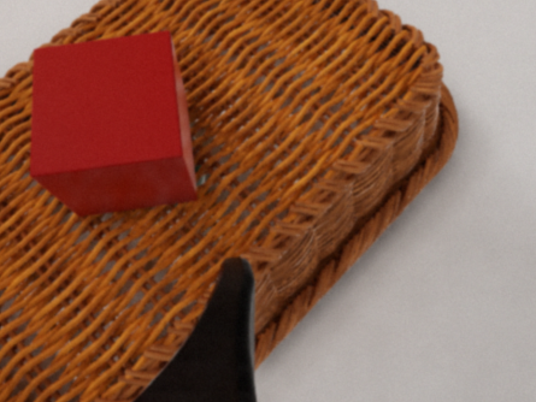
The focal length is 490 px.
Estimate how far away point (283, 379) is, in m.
0.228
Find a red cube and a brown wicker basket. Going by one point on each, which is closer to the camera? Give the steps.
Red cube: at (94, 93), depth ~ 16.0 cm
Brown wicker basket: at (286, 277), depth ~ 20.7 cm
Depths: 16.0 < 20.7
Closer to the camera: red cube
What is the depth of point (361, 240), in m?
0.235
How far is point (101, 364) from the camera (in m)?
0.172
